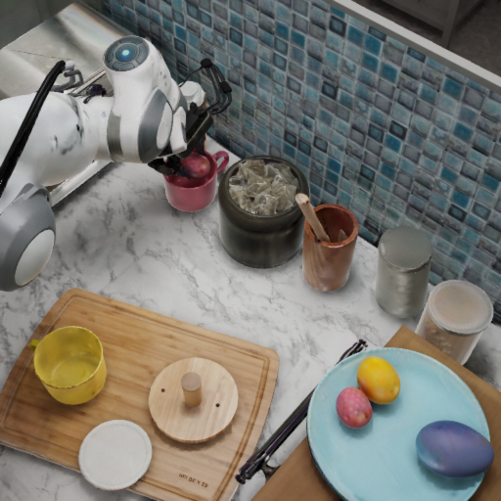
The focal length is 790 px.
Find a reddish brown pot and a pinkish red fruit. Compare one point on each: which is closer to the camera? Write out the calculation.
Reddish brown pot: pixel (330, 263), depth ~ 134.6 cm
Pinkish red fruit: pixel (353, 402), depth ~ 111.4 cm
Compare the depths: 111.4 < 134.6
Closer: pinkish red fruit
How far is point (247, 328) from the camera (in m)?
1.387
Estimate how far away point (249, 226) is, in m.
1.351
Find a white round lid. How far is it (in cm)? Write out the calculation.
Pixel: (124, 460)
Opposite edges: (78, 455), (151, 455)
Apparent size = 151 - 78 = 73 px
Real size ~ 11.4 cm
Depth = focal length * real size / apparent size = 790 * 11.4 / 73 = 123.4 cm
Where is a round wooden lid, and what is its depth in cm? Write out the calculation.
Pixel: (198, 393)
Opposite edges: (151, 414), (236, 386)
Apparent size = sqrt((236 - 151)**2 + (414 - 386)**2) = 89 px
Real size ~ 14.2 cm
Depth = focal length * real size / apparent size = 790 * 14.2 / 89 = 126.0 cm
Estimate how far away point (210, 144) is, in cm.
163.4
